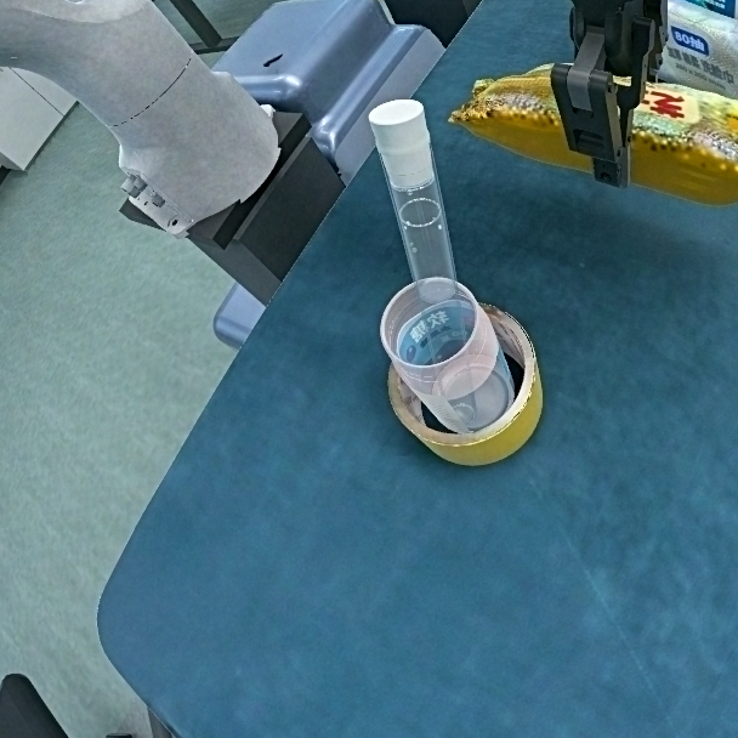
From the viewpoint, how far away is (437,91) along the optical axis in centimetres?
48.7

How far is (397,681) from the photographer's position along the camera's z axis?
0.298 meters

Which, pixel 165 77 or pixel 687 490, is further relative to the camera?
pixel 165 77

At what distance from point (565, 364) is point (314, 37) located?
505 millimetres

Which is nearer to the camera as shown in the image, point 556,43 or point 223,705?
point 223,705

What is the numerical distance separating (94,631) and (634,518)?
1.547 m

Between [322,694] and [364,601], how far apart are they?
0.073 m

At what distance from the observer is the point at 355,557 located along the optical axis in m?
0.342

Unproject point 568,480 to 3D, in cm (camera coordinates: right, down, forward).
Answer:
(12.4, 6.8, 31.0)

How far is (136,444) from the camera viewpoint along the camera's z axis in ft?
4.863

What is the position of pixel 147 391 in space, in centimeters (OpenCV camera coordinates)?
(-68.1, 6.7, 154.7)

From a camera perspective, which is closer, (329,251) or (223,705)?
(223,705)

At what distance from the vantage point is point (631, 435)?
11.97 inches

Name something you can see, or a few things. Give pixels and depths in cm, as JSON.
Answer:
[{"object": "clear tube", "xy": [415, 206], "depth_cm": 20.5}, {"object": "yellow snack pack", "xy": [676, 125], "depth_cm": 22.6}]

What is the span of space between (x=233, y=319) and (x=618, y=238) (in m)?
0.864

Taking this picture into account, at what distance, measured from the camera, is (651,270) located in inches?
13.28

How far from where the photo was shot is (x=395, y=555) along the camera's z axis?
0.333 meters

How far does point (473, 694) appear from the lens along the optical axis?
0.278m
